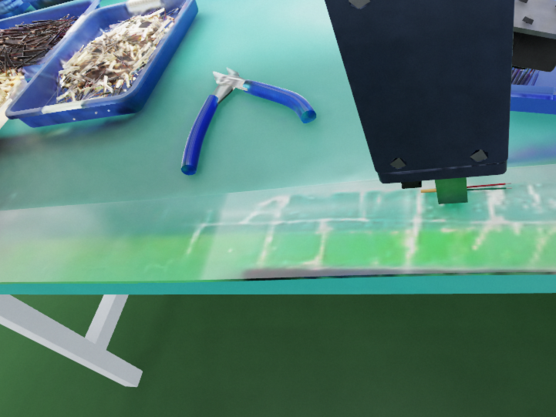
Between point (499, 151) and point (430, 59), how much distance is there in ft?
0.13

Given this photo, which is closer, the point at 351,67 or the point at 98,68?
the point at 351,67

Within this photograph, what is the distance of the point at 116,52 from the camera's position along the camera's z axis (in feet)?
1.66

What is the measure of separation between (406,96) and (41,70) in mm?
522

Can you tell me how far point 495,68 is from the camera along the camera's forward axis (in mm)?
109

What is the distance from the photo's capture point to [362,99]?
0.413 feet

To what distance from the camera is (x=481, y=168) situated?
0.452 feet

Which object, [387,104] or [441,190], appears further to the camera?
[441,190]

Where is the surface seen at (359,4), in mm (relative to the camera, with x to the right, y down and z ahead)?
(20, -50, 103)

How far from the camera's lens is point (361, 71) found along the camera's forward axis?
0.12 meters

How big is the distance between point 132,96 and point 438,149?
14.04 inches

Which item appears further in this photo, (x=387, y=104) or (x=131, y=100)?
(x=131, y=100)

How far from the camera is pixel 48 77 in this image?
1.728 feet

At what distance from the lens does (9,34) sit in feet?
2.01

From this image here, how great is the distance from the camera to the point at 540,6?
0.570 ft

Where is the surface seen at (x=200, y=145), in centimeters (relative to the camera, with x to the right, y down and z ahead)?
(-6.4, -5.3, 36.8)

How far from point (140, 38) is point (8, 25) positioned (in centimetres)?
32.2
